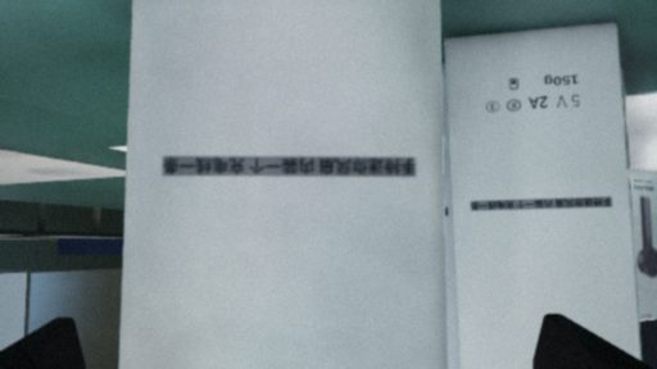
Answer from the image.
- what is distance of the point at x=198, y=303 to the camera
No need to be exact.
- 0.12 metres
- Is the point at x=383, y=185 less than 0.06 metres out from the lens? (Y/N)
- N
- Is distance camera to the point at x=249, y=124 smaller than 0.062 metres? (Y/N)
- N
